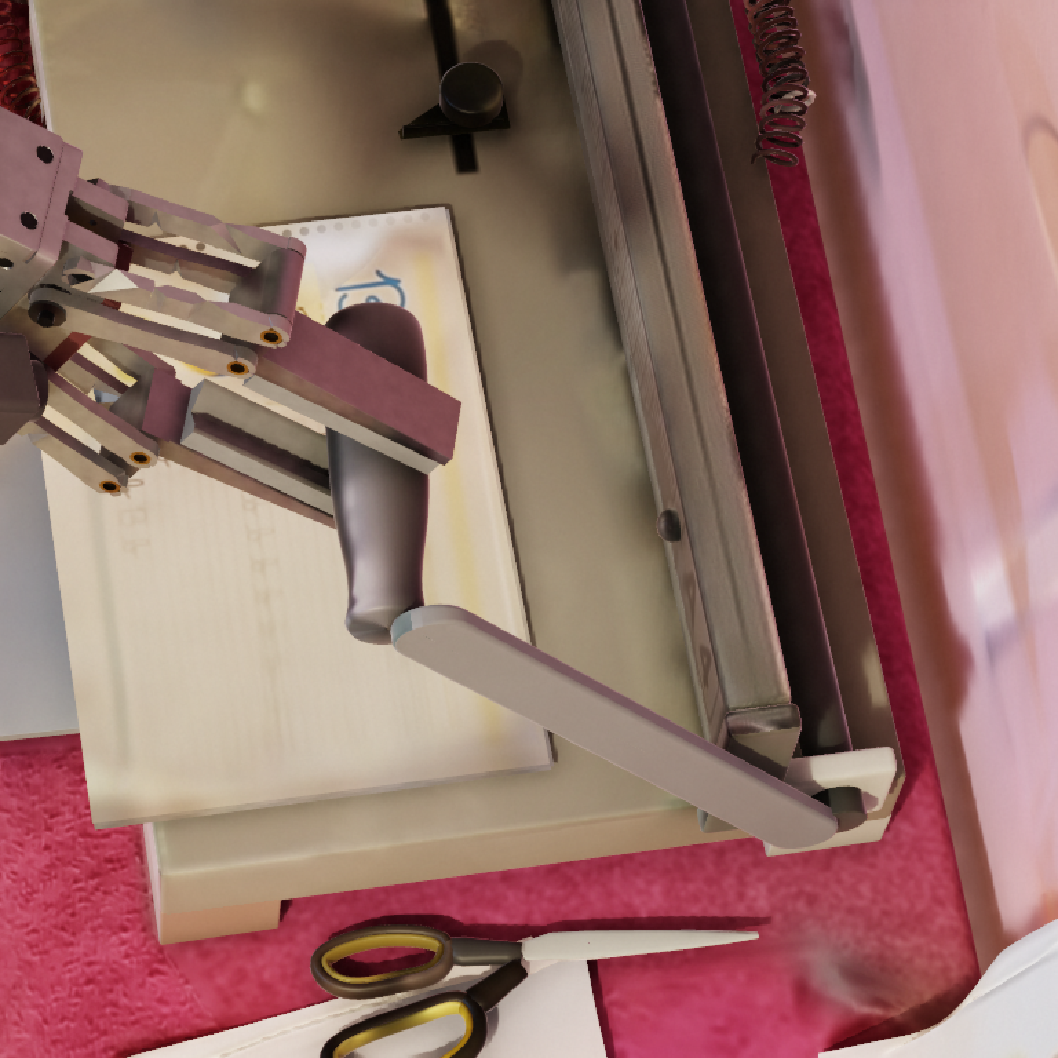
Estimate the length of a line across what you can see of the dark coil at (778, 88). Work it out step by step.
Actual size: about 5.6 cm
Edges: (774, 7), (782, 165)
Size in pixels = sqrt((782 - 774)^2 + (165 - 7)^2) = 158 px
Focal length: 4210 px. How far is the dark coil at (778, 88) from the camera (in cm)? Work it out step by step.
Distance = focal length * actual size / size in pixels = 4210 * 5.6 / 158 = 149.2 cm
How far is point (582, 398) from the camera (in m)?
1.42
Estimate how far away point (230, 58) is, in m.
1.47
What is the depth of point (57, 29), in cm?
147.2
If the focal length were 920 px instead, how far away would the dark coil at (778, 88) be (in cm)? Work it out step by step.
Distance = focal length * actual size / size in pixels = 920 * 5.6 / 158 = 32.6 cm
